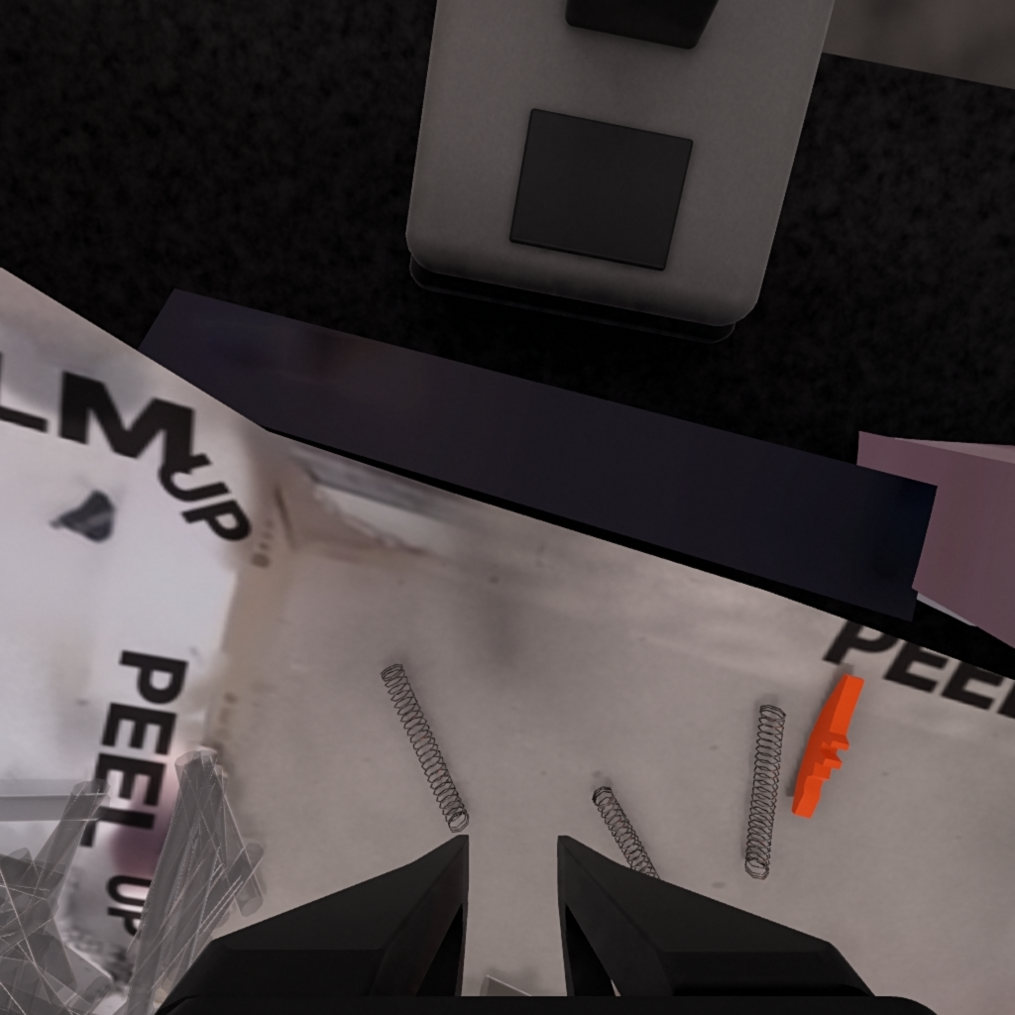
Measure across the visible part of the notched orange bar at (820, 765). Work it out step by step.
Actual span: about 4.8 cm
Edge pixels: (804, 816), (851, 675)
Span in pixels = sqrt((851 - 804)^2 + (816 - 675)^2) = 149 px
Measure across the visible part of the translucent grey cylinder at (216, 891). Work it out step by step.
Actual span: about 3.5 cm
Edge pixels: (153, 875), (262, 903)
Span in pixels = sqrt((262 - 153)^2 + (903 - 875)^2) = 113 px
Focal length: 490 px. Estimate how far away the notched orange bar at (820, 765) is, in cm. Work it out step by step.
Depth = focal length * actual span / span in pixels = 490 * 4.8 / 149 = 15.8 cm
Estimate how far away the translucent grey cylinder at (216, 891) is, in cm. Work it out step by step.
Depth = focal length * actual span / span in pixels = 490 * 3.5 / 113 = 15.2 cm
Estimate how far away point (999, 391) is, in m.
0.83
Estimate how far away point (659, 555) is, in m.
0.89
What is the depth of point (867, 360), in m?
0.82
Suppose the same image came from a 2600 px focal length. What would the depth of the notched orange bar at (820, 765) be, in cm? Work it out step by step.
Depth = focal length * actual span / span in pixels = 2600 * 4.8 / 149 = 83.8 cm
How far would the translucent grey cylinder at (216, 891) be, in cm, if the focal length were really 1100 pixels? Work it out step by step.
Depth = focal length * actual span / span in pixels = 1100 * 3.5 / 113 = 34.1 cm
